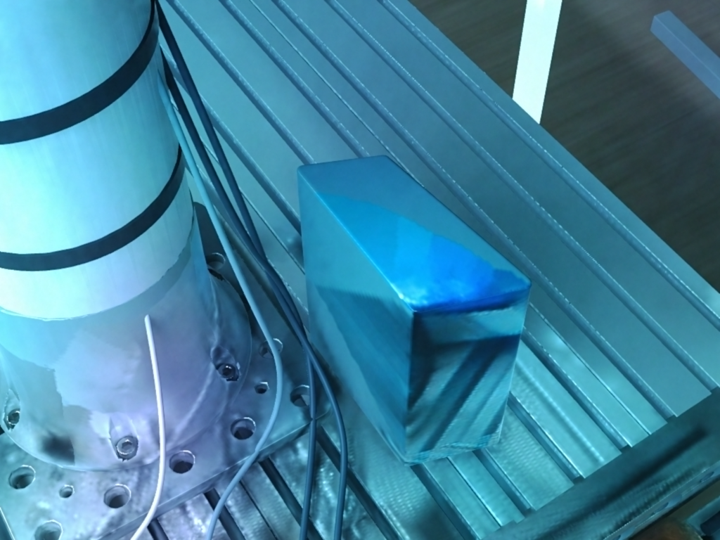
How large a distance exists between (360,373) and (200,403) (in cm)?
10.4

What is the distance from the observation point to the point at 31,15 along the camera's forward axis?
41.0cm

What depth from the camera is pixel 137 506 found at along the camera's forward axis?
2.100 ft

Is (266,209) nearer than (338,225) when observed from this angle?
No

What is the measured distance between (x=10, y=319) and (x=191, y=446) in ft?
0.514

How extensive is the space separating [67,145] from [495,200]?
41.4cm

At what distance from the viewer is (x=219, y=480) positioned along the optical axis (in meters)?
0.661

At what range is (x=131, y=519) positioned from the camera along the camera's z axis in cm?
63.5

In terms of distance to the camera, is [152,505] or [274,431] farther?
[274,431]

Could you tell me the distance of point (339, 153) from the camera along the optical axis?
2.735 feet

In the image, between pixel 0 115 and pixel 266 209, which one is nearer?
pixel 0 115

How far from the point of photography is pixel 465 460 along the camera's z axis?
0.671 metres

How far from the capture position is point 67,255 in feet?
1.682

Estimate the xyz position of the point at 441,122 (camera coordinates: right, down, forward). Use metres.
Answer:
(0.067, -0.121, 0.853)

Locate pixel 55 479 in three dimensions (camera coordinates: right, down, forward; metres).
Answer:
(-0.191, 0.131, 0.651)

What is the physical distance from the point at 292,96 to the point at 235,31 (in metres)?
0.098

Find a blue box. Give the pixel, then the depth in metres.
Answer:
[382, 278], 0.542 metres

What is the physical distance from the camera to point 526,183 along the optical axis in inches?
31.99
